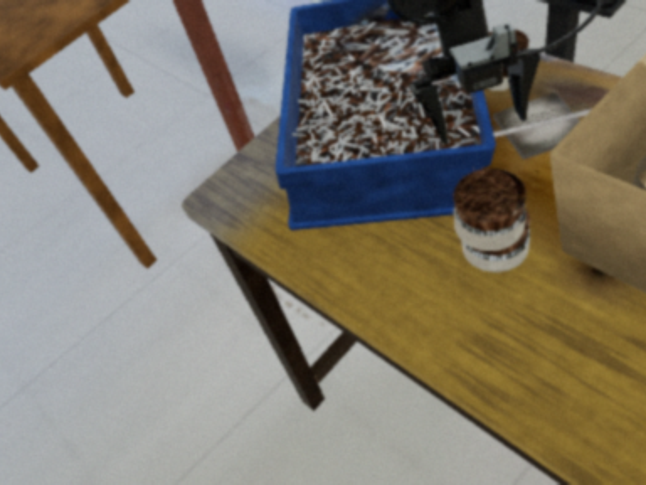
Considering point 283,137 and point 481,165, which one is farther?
point 283,137

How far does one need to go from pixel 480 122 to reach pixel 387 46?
11.38 inches

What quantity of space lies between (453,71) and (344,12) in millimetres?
422

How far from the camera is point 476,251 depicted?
2.768 feet

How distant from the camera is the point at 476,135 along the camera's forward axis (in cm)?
86.6

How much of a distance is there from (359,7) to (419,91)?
43.0cm

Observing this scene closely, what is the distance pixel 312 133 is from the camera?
96.8cm

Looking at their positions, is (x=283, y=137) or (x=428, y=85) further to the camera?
(x=283, y=137)

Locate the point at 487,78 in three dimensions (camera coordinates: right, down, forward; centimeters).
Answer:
(17.6, -17.7, 68.7)

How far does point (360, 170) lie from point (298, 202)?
0.396 feet

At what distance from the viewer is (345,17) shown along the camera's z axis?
1.125m

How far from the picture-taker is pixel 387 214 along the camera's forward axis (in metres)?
0.947

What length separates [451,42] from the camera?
2.455ft

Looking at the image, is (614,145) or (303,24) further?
(303,24)

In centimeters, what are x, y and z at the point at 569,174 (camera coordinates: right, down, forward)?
(28.6, -7.9, 74.6)

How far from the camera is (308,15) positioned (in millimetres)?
1124

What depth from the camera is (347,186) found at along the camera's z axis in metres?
0.897
